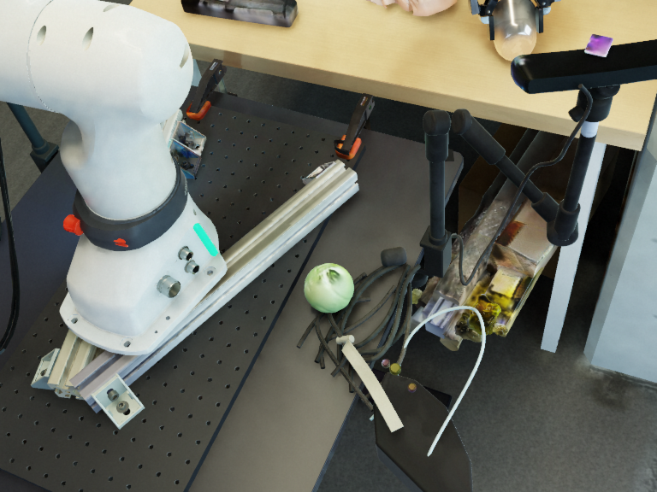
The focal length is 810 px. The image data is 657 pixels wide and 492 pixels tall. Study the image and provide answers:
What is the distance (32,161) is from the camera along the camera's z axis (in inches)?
90.28

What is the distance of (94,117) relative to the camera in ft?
2.436

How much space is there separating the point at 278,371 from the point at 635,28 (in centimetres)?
78.7

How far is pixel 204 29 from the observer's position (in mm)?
1394

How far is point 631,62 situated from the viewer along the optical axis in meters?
0.721

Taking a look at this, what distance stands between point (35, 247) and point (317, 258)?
0.414 meters

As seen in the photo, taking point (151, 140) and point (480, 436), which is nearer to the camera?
point (151, 140)

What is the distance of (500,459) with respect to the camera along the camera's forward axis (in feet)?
5.414

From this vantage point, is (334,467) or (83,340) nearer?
(83,340)

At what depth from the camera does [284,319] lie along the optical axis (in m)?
1.046

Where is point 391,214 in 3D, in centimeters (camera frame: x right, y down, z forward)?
(8.7, -4.3, 112.2)

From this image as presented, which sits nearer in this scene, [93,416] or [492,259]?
[93,416]

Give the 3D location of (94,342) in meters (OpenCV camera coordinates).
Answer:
(-0.281, 0.117, 0.969)

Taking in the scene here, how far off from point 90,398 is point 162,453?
0.354 feet

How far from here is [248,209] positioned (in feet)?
3.771

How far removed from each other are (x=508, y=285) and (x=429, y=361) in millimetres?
369

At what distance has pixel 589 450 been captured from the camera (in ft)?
5.379
